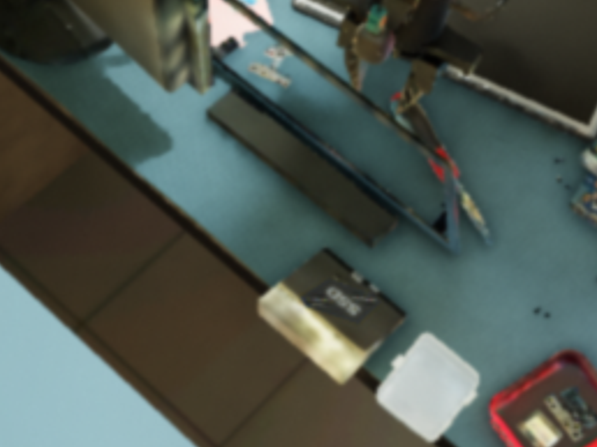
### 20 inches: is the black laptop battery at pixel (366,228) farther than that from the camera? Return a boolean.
true

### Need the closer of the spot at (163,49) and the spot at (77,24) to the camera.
the spot at (163,49)

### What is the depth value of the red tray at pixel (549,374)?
about 40 inches

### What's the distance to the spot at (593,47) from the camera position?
about 47 inches

